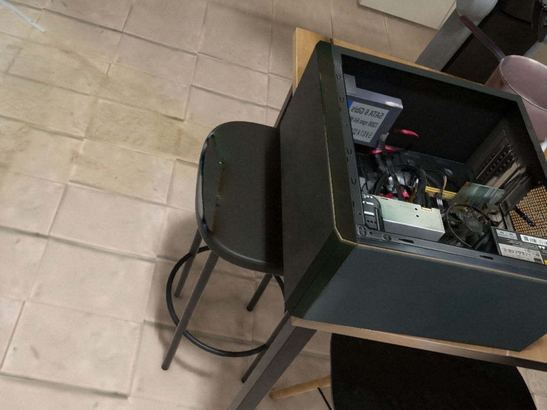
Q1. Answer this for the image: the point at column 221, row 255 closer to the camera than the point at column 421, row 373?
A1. yes

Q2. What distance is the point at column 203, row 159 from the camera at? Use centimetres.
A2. The point at column 203, row 159 is at a depth of 114.3 centimeters.

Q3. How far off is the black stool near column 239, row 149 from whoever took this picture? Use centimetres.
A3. The photo places the black stool near column 239, row 149 at a depth of 118.9 centimeters.

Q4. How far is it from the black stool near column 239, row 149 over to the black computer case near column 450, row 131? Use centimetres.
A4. Measured in 3D, the distance from the black stool near column 239, row 149 to the black computer case near column 450, row 131 is 41.5 centimeters.

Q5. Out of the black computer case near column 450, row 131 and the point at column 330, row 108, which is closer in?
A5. Weighing the black computer case near column 450, row 131 against the point at column 330, row 108 for camera distance, the nearer is the point at column 330, row 108.

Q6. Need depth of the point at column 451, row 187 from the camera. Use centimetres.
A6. The scene depth at the point at column 451, row 187 is 111.9 centimeters.

